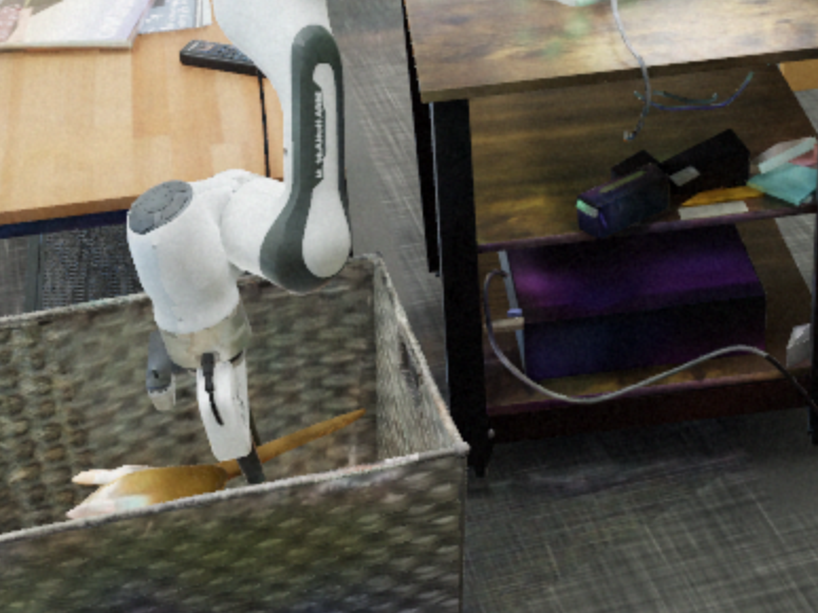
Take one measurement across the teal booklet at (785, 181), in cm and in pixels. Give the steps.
Real size: about 7.2 cm
Edges: (756, 174), (815, 189)
Size in the image = sqrt((815 - 756)^2 + (189 - 174)^2) = 61 px
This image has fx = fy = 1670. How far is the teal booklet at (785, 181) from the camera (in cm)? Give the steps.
Distance = focal length * real size / size in the image = 1670 * 7.2 / 61 = 197.1 cm
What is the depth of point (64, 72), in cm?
209.5
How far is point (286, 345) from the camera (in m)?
1.92
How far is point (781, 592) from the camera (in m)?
1.94
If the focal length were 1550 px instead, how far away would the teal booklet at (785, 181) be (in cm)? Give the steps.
Distance = focal length * real size / size in the image = 1550 * 7.2 / 61 = 183.0 cm
